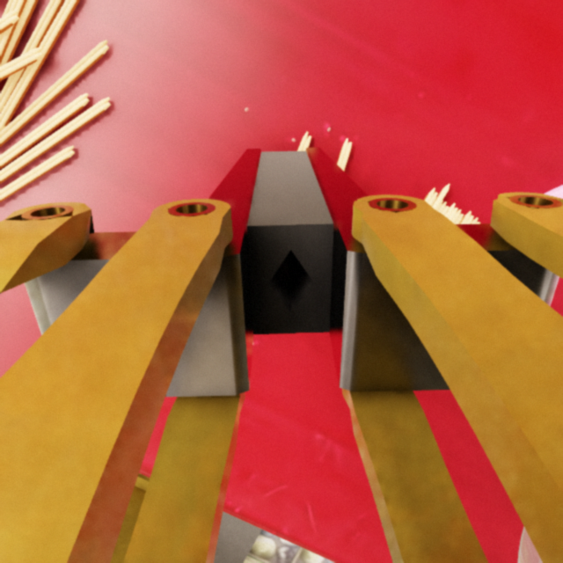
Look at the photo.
Is the pale wooden stick near (48, 163) more than 60mm from where the picture was taken? Answer yes or no.
yes
In this picture, how far from the camera is the spot at (285, 249) (mm)?
66mm
So is the spot at (299, 218) further from the camera than 30mm, would you say? Answer yes or no.
yes
